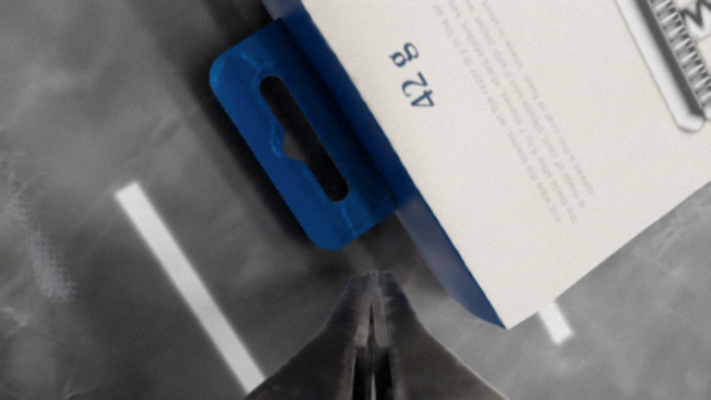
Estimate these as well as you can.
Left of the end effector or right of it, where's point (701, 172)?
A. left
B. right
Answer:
B
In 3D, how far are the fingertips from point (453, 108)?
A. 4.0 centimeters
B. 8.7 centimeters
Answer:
A
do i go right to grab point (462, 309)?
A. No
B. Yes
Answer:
B
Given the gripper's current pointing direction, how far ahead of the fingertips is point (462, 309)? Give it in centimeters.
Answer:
0.6 centimeters
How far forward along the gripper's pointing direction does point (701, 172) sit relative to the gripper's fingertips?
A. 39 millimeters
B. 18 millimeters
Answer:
B
